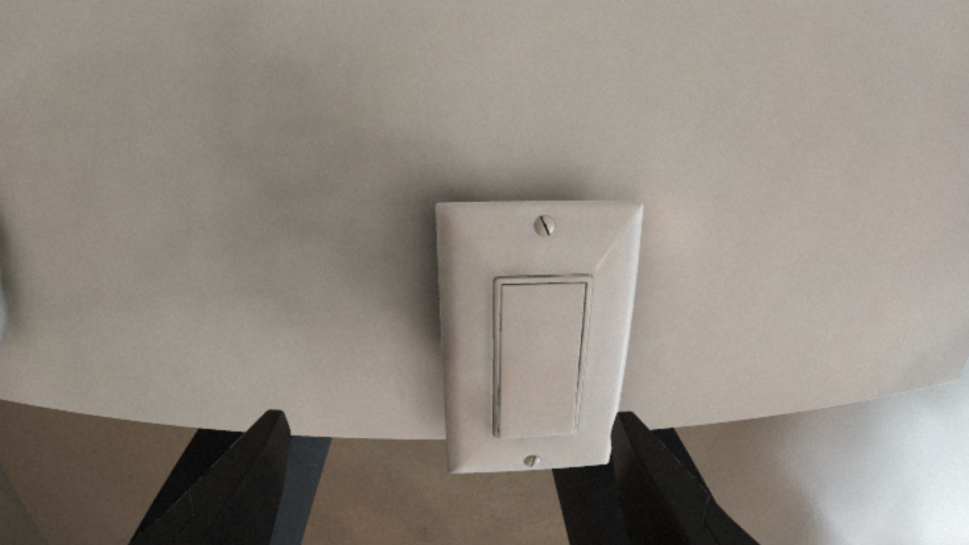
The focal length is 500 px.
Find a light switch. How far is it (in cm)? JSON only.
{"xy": [545, 292], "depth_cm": 16.9}
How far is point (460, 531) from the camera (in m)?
1.294
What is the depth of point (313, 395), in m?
0.224
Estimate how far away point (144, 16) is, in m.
0.158
